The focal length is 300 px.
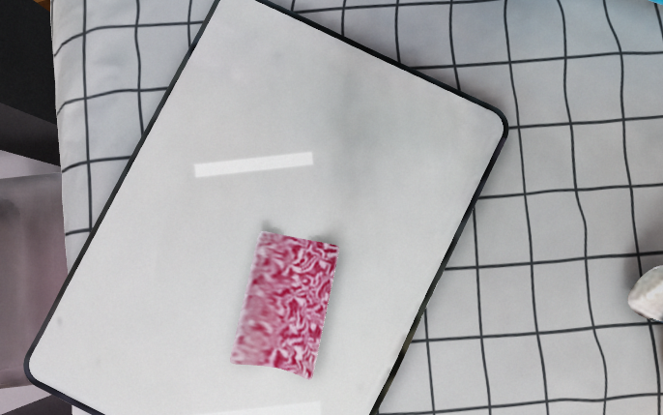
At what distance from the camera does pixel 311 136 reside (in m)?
0.219

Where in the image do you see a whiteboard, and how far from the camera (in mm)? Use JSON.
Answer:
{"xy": [122, 348], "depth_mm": 222}

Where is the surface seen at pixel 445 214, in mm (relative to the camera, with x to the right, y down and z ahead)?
(79, 6, 187)

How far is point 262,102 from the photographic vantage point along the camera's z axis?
0.759 feet

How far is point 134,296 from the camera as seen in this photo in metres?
0.226

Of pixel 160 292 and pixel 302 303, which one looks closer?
pixel 302 303

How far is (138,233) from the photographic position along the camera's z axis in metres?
0.234

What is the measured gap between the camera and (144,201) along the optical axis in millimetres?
237

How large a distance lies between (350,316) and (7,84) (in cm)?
46.0

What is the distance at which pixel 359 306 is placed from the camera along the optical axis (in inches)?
7.47

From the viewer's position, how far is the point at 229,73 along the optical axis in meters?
0.240

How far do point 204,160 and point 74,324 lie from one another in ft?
0.455

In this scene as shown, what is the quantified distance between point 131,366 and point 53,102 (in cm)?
38.7

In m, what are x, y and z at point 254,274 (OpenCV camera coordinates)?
(-0.045, 0.046, 0.205)

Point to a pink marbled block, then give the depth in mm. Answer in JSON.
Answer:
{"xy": [275, 310], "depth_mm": 201}

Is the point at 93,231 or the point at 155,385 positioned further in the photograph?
the point at 93,231

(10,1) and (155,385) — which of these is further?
(10,1)

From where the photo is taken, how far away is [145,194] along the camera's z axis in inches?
9.37

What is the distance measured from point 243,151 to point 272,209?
45 mm
